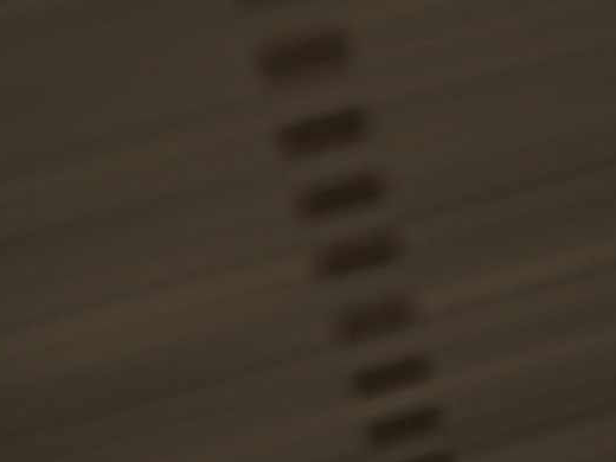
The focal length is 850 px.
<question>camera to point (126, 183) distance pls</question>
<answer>Roughly 15.8 cm from the viewpoint.</answer>
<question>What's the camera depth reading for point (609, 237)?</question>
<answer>17.5 cm, roughly.</answer>
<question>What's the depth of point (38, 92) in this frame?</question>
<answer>15.0 cm or so.</answer>
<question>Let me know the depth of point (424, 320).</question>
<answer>About 17.6 cm.</answer>
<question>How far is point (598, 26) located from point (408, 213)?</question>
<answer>Close to 5.1 cm.</answer>
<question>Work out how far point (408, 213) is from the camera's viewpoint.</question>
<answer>It's 16.7 cm away.</answer>
